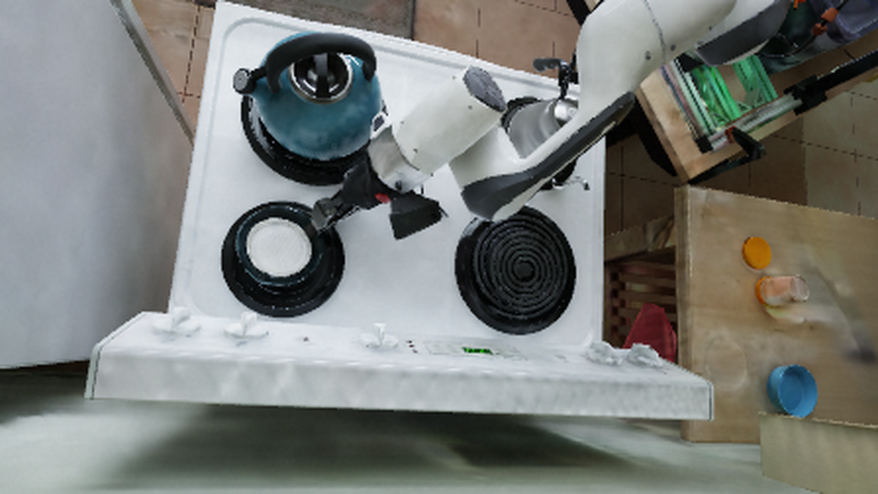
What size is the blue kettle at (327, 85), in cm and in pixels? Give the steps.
Real size ~ 19.9 cm
Edges: (270, 133), (372, 49)
Size in the image = sqrt((372 - 270)**2 + (133 - 49)**2) = 132 px
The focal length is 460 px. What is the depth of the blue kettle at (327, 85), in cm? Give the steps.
Distance from the camera = focal length * real size / size in the image = 460 * 19.9 / 132 = 69.3 cm
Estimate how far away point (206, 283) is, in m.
0.71
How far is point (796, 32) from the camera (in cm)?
97.1
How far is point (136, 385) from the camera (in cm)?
45.1
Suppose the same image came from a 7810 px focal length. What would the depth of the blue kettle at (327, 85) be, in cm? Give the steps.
Distance from the camera = focal length * real size / size in the image = 7810 * 19.9 / 132 = 1177.4 cm
